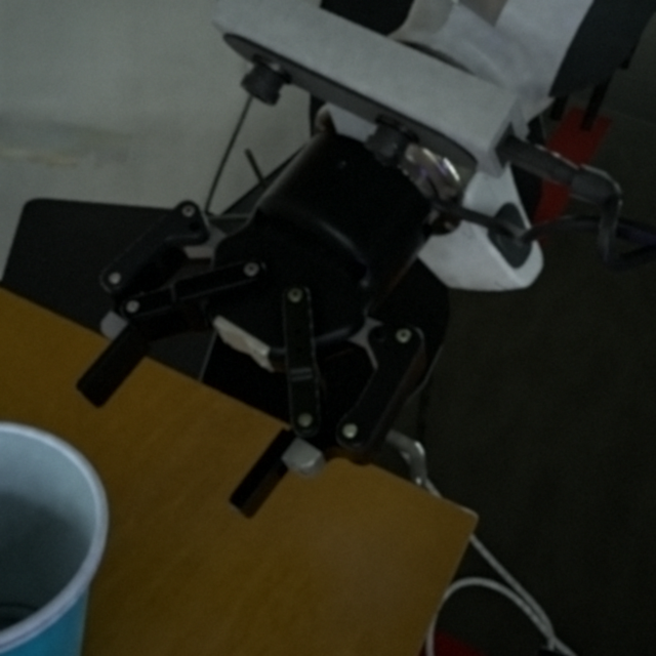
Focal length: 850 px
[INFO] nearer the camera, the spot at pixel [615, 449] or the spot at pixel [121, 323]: the spot at pixel [121, 323]
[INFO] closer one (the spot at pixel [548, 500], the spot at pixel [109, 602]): the spot at pixel [109, 602]
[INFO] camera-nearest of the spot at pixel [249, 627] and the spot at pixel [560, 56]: the spot at pixel [560, 56]
